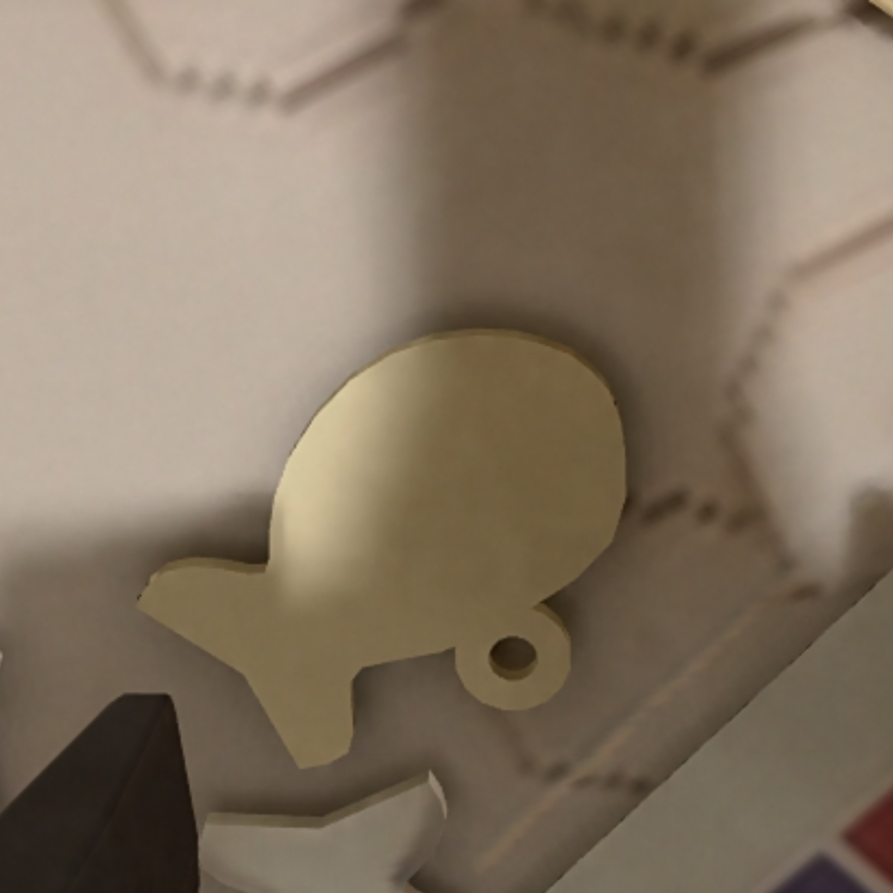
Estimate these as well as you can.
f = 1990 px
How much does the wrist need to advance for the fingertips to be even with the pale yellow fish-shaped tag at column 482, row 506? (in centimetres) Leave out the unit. 4.2
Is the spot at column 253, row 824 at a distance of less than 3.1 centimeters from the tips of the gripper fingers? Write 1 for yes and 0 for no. 0
